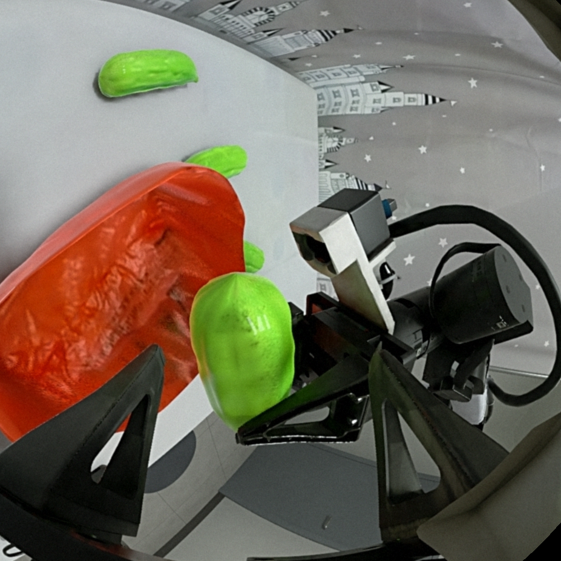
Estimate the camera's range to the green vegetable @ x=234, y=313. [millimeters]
101 millimetres
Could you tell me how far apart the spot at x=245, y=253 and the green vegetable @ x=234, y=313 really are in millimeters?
276 millimetres
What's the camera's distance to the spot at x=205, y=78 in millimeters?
286 millimetres
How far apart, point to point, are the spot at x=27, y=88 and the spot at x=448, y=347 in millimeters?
441 millimetres
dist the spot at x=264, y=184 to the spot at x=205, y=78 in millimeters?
215 millimetres
